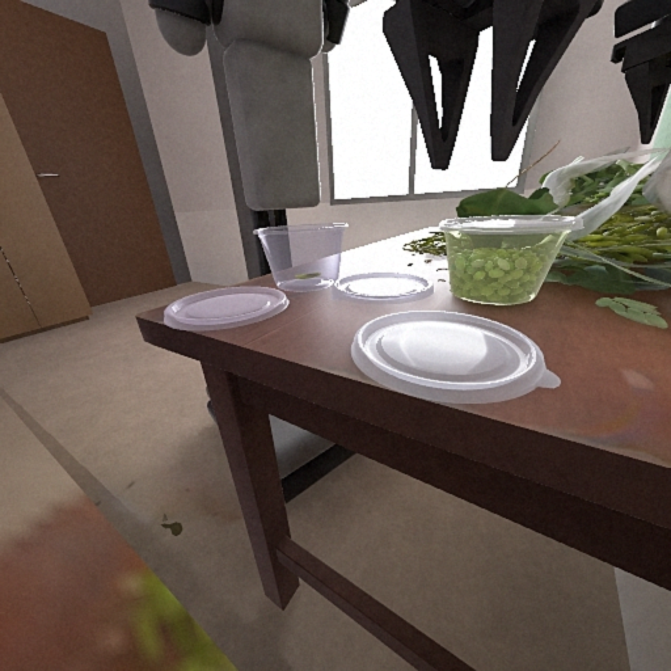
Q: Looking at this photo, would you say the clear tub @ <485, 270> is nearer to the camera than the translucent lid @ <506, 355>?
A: no
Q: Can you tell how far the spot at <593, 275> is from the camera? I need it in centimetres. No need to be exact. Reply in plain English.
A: The distance from the camera to the spot at <593, 275> is 31 cm.
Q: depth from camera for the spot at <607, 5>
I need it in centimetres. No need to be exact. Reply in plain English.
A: The spot at <607, 5> sits 108 cm from the camera.
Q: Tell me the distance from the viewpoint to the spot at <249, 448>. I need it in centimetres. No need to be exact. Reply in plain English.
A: The spot at <249, 448> lies at roughly 38 cm from the camera.
